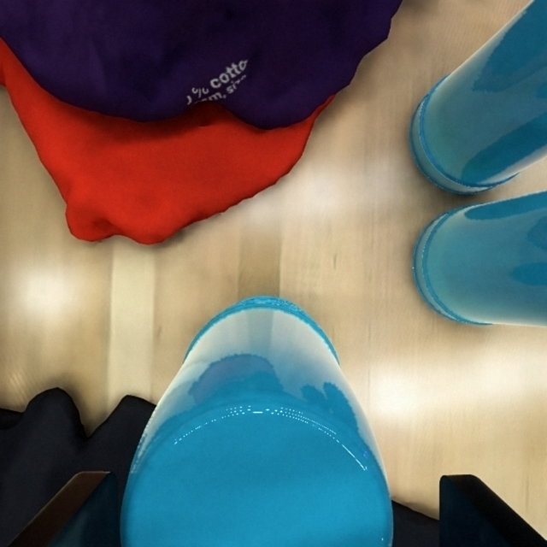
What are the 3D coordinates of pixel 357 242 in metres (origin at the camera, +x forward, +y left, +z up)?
(0.242, -0.053, 0.020)

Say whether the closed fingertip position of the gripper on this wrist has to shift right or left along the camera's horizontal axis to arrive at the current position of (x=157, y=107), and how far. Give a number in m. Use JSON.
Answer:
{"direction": "left", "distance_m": 0.058}

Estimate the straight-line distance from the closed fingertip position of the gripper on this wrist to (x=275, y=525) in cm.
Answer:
1.2

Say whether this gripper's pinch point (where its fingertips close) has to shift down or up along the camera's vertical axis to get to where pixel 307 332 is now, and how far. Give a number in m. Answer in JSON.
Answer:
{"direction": "up", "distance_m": 0.028}

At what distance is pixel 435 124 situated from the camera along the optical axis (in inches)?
8.37

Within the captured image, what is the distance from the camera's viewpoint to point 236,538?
7.1 centimetres

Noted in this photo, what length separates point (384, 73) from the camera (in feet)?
0.800

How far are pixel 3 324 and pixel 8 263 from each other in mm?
37

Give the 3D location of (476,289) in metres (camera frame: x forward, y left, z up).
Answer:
(0.183, -0.097, -0.008)

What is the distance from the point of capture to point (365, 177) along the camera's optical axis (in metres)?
0.243

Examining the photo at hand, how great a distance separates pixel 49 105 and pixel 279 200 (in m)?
0.136

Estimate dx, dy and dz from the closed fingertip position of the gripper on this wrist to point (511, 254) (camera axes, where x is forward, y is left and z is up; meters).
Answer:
(0.071, -0.095, 0.057)

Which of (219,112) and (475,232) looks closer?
(475,232)

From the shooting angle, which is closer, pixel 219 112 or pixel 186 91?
pixel 186 91

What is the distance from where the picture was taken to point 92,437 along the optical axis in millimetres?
222

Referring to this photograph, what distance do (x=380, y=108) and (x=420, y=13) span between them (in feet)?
0.218

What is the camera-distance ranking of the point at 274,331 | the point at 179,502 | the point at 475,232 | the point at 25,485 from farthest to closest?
the point at 25,485
the point at 475,232
the point at 274,331
the point at 179,502

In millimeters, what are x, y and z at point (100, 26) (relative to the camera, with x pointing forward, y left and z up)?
(160, 72, 104)

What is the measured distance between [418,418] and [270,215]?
0.158 metres

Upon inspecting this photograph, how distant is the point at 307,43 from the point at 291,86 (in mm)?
23

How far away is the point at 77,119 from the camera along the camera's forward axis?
0.208m

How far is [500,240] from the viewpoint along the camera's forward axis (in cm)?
16.3

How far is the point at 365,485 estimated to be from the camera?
71 millimetres

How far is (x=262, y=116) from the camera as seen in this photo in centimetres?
20.9

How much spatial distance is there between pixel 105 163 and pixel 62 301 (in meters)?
0.090

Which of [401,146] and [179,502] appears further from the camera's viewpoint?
[401,146]

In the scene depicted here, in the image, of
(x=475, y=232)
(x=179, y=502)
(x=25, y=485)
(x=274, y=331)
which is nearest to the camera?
(x=179, y=502)
